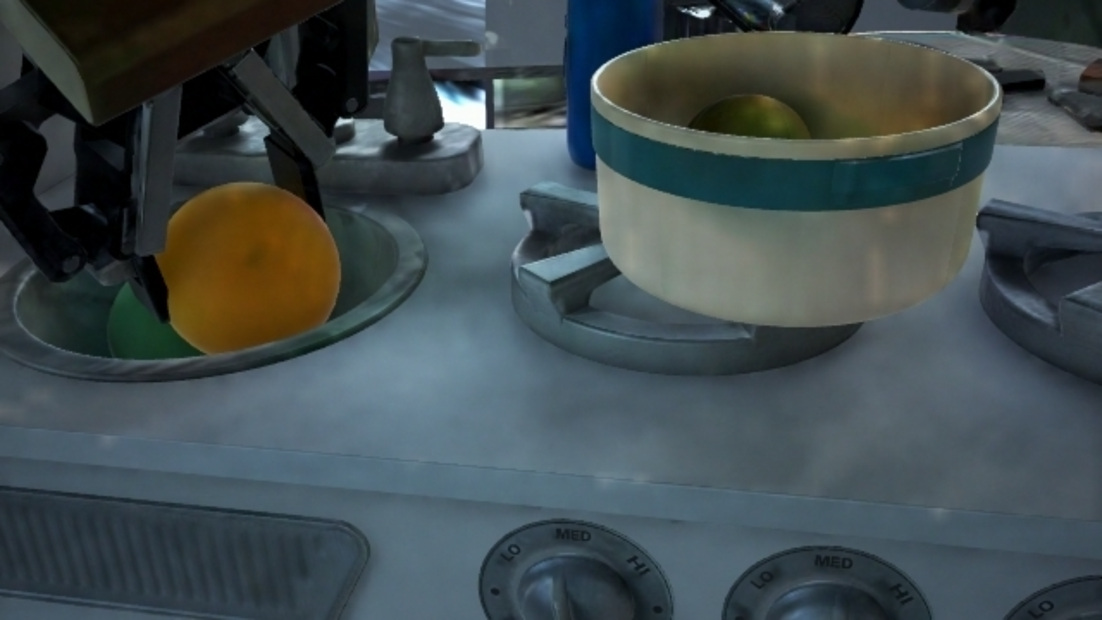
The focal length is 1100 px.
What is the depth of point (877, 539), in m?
0.30
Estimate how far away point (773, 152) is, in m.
0.29
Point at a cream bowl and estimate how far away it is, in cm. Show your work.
Pixel: (913, 198)
Edges: (597, 179), (984, 179)
Apparent size = 984 - 597 = 387 px
True size ≈ 11.2 cm
Distance from the camera = focal length × true size / apparent size = 1100 × 11.2 / 387 = 31.8 cm
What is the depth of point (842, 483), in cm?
29.9
